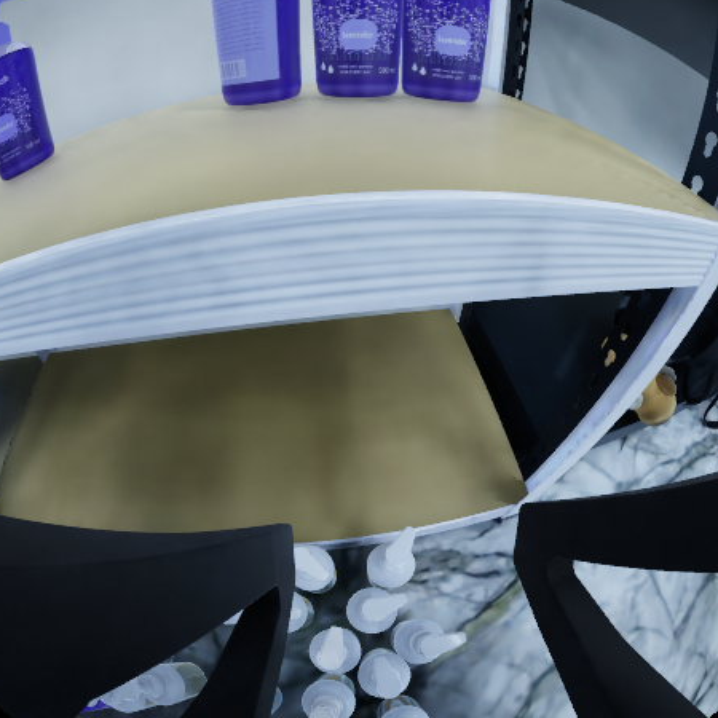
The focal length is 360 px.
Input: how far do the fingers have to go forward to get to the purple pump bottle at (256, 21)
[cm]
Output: approx. 10.0cm
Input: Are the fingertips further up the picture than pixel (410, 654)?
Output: yes
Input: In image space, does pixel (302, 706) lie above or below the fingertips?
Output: below
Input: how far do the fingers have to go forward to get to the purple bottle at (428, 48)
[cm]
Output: approx. 12.9cm
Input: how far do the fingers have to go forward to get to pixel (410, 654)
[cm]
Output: approx. 21.5cm
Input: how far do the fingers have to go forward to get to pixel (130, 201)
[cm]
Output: approx. 4.0cm
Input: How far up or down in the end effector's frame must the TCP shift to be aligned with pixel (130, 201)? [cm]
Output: up: 9.6cm
